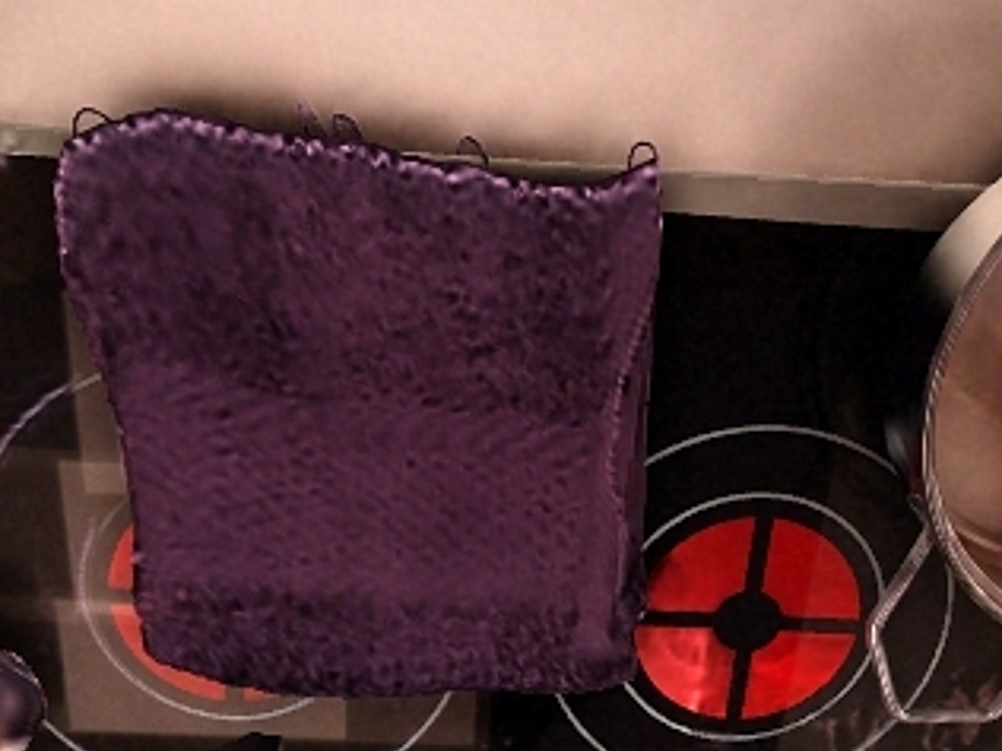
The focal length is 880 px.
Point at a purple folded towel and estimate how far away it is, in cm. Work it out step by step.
Pixel: (458, 473)
Edge pixels: (358, 133), (358, 700)
Size in pixels = 700 - 133 = 567 px
Real size: about 11.0 cm
Depth = focal length * real size / size in pixels = 880 * 11.0 / 567 = 17.1 cm
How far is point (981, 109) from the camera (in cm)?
16.3
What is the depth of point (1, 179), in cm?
16.0
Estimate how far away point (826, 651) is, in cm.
19.8
